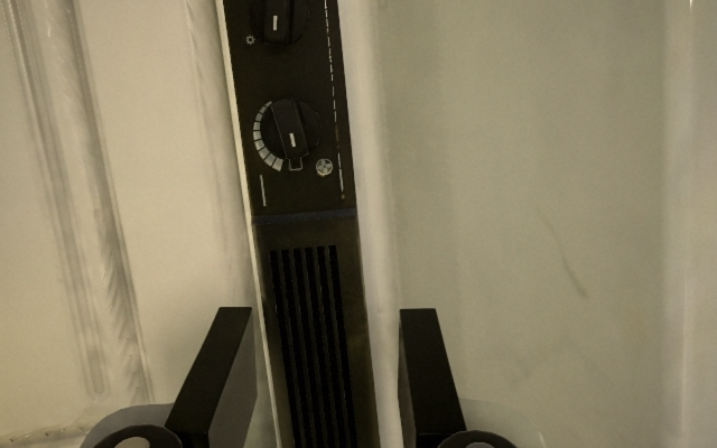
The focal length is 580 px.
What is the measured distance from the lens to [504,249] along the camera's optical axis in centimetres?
20.0

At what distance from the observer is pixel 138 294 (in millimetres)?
286

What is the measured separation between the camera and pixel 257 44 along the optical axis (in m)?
0.26

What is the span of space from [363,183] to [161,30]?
0.12 m

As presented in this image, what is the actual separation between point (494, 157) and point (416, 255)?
0.07m

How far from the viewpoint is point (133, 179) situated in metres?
0.28

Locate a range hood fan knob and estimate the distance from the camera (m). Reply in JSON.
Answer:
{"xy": [291, 118], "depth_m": 0.256}

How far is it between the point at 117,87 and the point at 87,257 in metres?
0.08

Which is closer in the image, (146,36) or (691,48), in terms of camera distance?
(691,48)

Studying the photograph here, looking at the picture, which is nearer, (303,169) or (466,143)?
(466,143)

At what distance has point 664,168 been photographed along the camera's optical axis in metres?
0.14

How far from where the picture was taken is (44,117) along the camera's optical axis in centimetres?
26.7

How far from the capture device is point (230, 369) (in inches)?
3.71

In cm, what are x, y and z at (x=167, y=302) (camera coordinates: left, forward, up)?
(9.6, 28.9, -4.0)

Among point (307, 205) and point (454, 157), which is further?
point (307, 205)

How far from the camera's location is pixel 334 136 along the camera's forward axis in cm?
26.7

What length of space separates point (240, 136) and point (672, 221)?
0.628 feet

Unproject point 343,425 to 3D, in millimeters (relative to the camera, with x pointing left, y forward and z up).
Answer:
(8, 295, -103)
